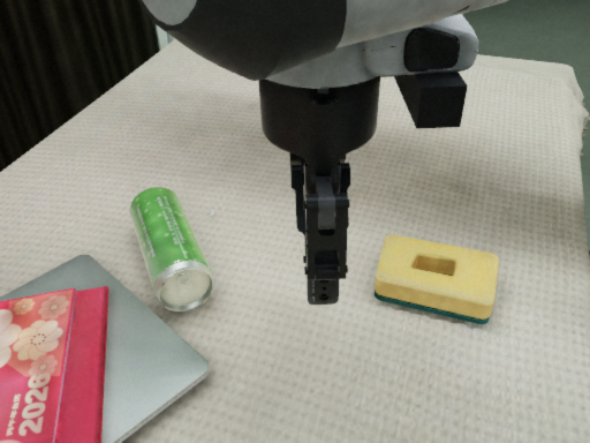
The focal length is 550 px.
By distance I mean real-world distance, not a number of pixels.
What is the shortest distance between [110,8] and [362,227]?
827mm

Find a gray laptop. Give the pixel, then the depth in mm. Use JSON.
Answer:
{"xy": [165, 367], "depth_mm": 464}

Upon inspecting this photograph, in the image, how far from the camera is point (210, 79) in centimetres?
94.6

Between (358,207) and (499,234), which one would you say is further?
(358,207)

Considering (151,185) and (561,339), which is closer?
(561,339)

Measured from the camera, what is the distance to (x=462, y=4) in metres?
0.203

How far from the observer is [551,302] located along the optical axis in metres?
0.530

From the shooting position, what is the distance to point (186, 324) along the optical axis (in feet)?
1.707

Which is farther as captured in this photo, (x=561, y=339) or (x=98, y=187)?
(x=98, y=187)

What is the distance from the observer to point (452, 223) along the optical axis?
0.627 m

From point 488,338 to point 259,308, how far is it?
212 millimetres

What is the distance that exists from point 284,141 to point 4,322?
32.8cm

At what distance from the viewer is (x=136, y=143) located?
78.3 centimetres

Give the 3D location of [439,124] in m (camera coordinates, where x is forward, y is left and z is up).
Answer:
(0.315, -0.082, 0.055)

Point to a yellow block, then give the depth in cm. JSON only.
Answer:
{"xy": [401, 276], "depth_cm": 52.1}

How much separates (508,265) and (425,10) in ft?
1.421

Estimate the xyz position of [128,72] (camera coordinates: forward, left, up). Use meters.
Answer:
(1.237, 0.372, 0.334)

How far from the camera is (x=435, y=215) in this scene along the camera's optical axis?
2.098 feet

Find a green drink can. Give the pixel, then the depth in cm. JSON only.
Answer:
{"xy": [175, 272], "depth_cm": 49.6}

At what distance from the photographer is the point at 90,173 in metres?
0.726
